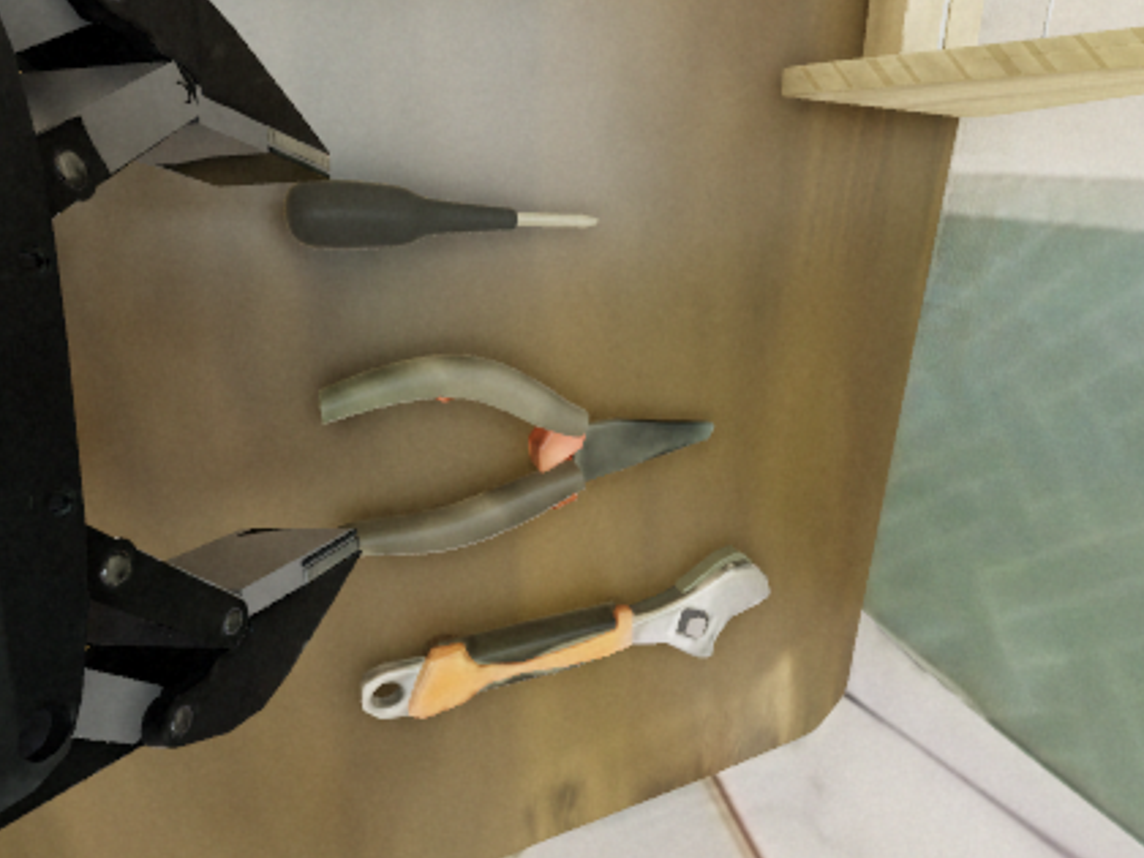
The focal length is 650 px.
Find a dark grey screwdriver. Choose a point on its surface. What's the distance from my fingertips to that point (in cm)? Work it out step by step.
Where the fingertips would meet: at (309, 356), depth ≈ 15.6 cm
Dark grey screwdriver: at (382, 219), depth ≈ 20.4 cm
Forward = object depth - fingertip depth = 20.4 - 15.6 = 4.8 cm
Right of the fingertips ≈ -0.2 cm
Down from the fingertips ≈ -4.6 cm
Total distance = sqrt(forward^2 + right^2 + down^2) = sqrt(4.8^2 + (-0.2)^2 + (-4.6)^2) = 6.7 cm
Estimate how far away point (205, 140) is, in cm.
11.4
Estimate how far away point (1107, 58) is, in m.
0.200
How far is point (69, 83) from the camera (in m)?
0.096
